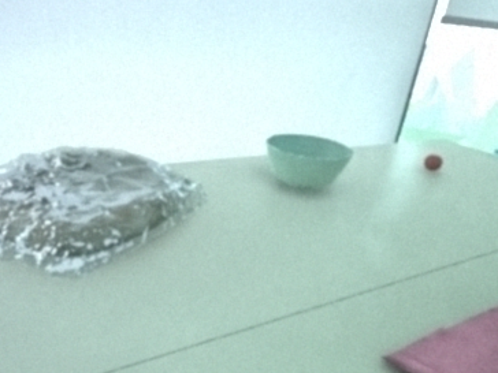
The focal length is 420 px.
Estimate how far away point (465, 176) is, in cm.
77.6
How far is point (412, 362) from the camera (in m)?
0.309
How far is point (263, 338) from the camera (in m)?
0.339
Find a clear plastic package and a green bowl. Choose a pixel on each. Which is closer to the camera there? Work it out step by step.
Clear plastic package: at (77, 224), depth ≈ 40.3 cm
Green bowl: at (298, 157), depth ≈ 59.5 cm
Comparison: 40.3 < 59.5
Answer: clear plastic package
